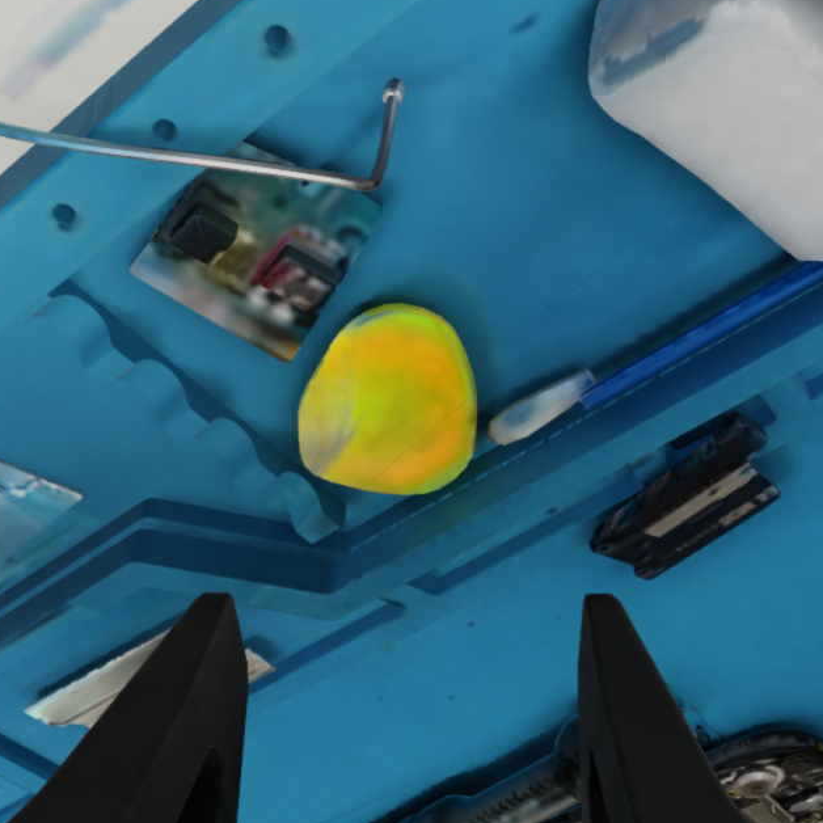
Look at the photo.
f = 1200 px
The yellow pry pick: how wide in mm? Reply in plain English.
The yellow pry pick has a width of 21 mm.
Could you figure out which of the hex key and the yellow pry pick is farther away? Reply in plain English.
Of the two, the hex key and the yellow pry pick, the farther is the yellow pry pick.
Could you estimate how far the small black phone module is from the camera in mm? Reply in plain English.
Relative to the camera, the small black phone module sits at a depth of 153 mm.
